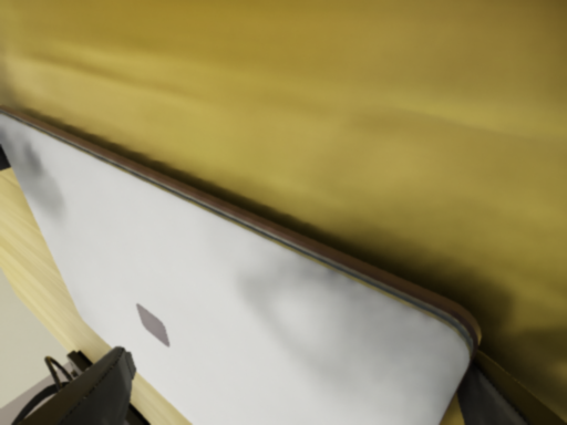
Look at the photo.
* **depth to the point at (86,241):** 0.215 meters.
* **nearer item, the point at (34,227) vs the silver laptop at (295,308):** The silver laptop at (295,308).
* **camera depth of the point at (356,372):** 0.107 meters.
